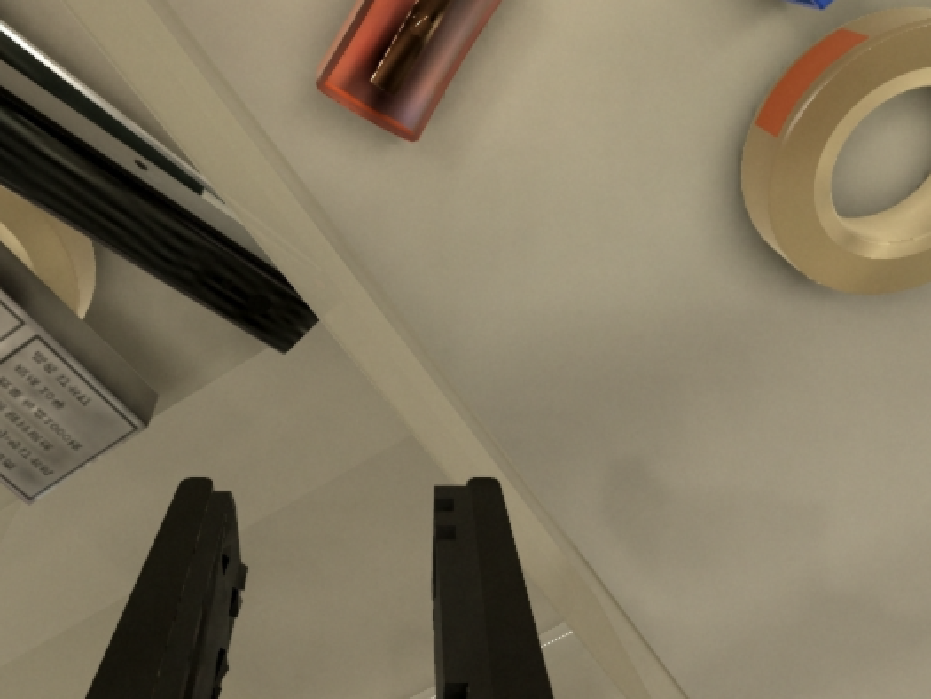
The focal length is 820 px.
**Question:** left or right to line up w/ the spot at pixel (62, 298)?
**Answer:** Left for the spot at pixel (62, 298).

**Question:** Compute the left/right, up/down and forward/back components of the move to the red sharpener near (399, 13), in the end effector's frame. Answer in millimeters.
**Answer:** The gripper should go 7 mm to the right, 46 mm up and 64 mm forward.

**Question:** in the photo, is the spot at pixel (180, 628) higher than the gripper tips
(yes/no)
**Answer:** No.

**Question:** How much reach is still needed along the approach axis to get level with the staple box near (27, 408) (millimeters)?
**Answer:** 43 mm more.

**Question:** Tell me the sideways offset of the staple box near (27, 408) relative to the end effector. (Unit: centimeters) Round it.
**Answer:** Best guess: 6 cm to the left.

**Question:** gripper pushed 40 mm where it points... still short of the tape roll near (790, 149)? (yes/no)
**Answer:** yes

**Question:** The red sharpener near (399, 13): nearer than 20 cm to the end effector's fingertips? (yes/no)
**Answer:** yes

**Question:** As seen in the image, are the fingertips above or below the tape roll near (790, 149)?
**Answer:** In the image, the fingertips are below the tape roll near (790, 149).

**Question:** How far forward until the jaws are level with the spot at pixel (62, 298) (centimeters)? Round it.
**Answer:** Estimated 5 cm.

